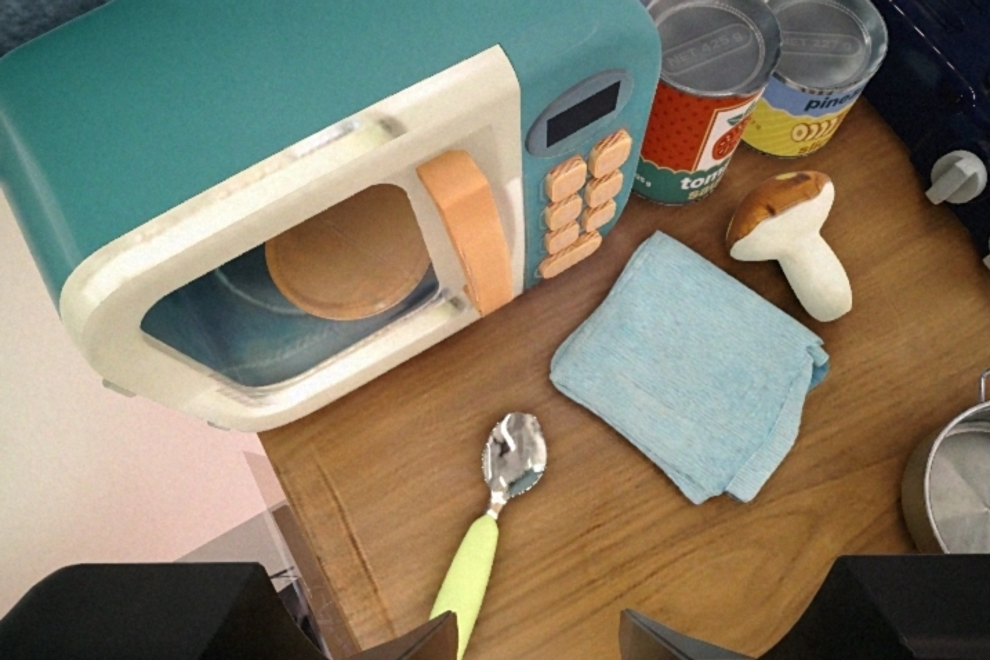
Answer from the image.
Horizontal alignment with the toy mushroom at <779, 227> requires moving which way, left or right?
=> right
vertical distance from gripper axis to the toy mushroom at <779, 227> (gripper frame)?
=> 0.057 m up
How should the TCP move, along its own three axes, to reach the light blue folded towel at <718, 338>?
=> 0.099 m right; 0.001 m up; 0.180 m forward
